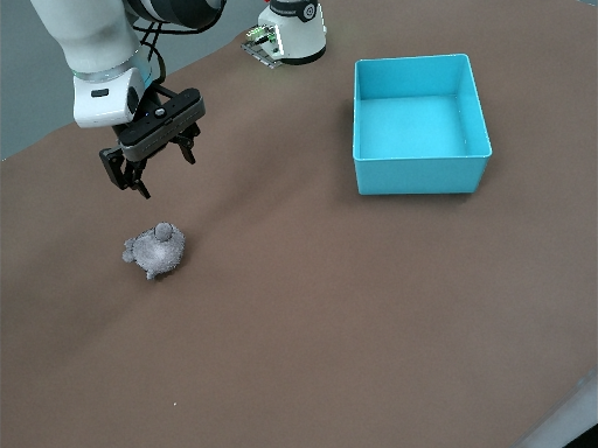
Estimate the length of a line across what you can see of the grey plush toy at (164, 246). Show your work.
Actual size ~ 9.4 cm
Edge pixels: (136, 262), (183, 236)
Size in the image = sqrt((183 - 136)**2 + (262 - 236)**2) = 54 px
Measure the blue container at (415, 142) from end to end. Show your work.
Actual size ~ 25.2 cm
Edge pixels: (354, 128), (484, 122)
Size in the image = sqrt((484 - 354)**2 + (128 - 122)**2) = 130 px
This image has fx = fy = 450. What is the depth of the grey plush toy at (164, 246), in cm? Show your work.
Distance from the camera = focal length * actual size / size in the image = 450 * 9.4 / 54 = 78.3 cm
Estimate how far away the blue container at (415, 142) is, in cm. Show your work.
Distance from the camera = focal length * actual size / size in the image = 450 * 25.2 / 130 = 87.2 cm
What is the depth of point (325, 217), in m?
0.870
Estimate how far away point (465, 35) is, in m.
1.195
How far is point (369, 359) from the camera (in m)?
0.686
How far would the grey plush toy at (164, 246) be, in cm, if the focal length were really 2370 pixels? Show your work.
Distance from the camera = focal length * actual size / size in the image = 2370 * 9.4 / 54 = 412.6 cm
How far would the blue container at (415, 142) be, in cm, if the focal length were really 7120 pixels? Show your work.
Distance from the camera = focal length * actual size / size in the image = 7120 * 25.2 / 130 = 1380.2 cm
